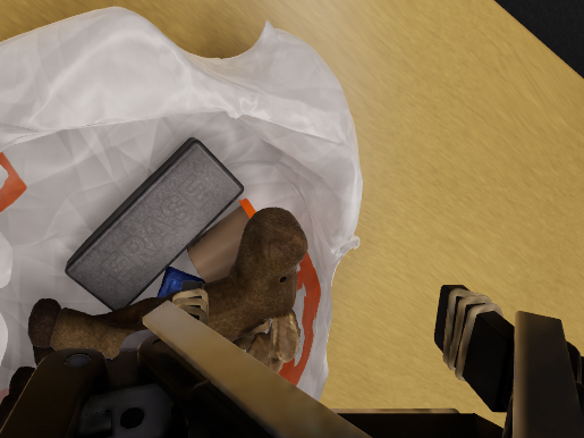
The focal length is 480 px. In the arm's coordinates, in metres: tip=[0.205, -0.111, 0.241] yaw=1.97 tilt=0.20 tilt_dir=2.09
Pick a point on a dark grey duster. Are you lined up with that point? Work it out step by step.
Dark grey duster: pixel (171, 216)
Spot straight below the gripper: (221, 198)
Offset right in the image ≈ -0.034 m
Offset up in the image ≈ -0.012 m
Image right, in the arm's axes = (cos(yaw), sin(yaw)) = (cos(1.97), sin(1.97)) = (-0.389, 0.921)
Image up, in the arm's axes = (-sin(yaw), cos(yaw)) = (-0.921, -0.389)
Move = offset right * image right + offset up * image up = -0.034 * (-0.389, 0.921) + (-0.012) * (-0.921, -0.389) = (0.024, -0.027) m
Target = tip + move = (0.205, -0.111) + (0.024, -0.027) = (0.229, -0.138) m
Length of the move = sqrt(0.024^2 + (-0.027)^2) = 0.036 m
Lined up (within 0.02 m)? 0.036 >= 0.02, so no
